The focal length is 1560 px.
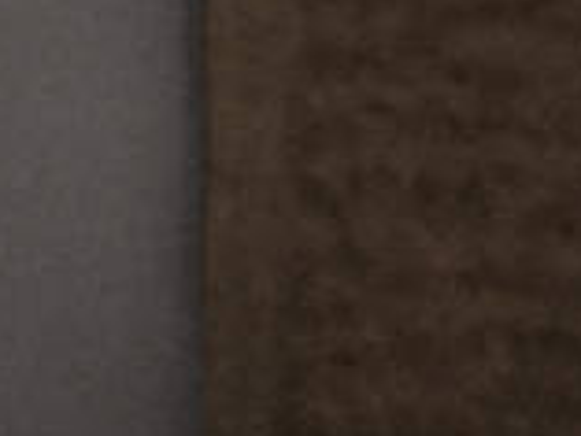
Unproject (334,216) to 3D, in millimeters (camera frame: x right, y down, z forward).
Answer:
(4, 0, 150)

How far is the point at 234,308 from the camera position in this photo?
157 mm

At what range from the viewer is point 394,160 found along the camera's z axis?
0.145 metres

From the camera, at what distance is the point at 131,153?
0.512ft

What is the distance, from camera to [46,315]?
16.8cm

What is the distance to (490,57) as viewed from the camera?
0.451 ft

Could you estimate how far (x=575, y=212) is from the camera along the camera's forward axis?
14.3 cm

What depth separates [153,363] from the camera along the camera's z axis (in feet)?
0.560

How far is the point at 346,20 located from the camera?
139 mm

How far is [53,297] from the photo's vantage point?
0.548ft

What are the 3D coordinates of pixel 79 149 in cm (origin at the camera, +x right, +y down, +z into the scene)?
(-2.1, -0.7, 15.6)

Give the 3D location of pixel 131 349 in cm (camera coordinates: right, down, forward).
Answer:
(-1.7, 1.4, 17.0)
